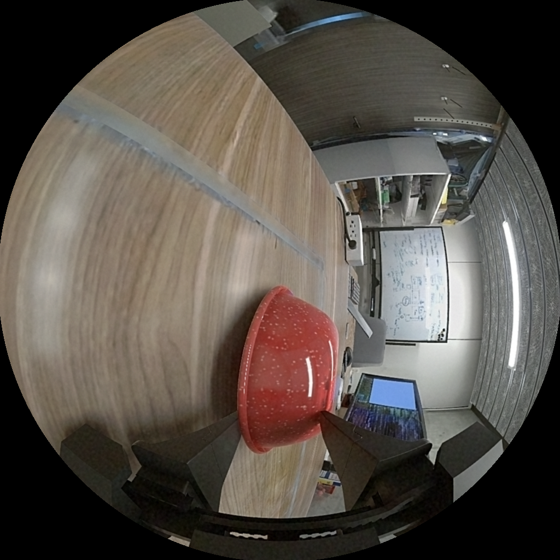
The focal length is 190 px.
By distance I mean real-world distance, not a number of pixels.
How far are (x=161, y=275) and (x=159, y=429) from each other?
98 millimetres

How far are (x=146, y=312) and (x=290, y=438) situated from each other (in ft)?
0.41

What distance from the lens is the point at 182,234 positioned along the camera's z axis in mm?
107

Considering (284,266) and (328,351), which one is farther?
(284,266)

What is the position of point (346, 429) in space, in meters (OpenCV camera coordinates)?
(0.034, 0.076, 0.075)

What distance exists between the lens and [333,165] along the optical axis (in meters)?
1.42

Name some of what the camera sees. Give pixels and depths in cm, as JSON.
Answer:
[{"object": "red bowl", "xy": [281, 356], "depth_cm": 11.4}]

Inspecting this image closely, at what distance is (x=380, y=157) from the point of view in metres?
1.22

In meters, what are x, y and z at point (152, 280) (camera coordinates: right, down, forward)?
(-0.070, 0.000, 0.090)

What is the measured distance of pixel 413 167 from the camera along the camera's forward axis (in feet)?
3.55

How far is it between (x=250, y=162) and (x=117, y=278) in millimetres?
154

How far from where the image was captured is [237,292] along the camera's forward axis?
5.96 inches

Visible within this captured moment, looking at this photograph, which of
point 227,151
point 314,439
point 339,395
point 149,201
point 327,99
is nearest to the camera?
point 149,201

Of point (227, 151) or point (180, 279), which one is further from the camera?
point (227, 151)

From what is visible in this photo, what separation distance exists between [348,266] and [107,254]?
1.897ft

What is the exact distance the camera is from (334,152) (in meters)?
1.43

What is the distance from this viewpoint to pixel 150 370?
3.32 inches

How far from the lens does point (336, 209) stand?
455 mm
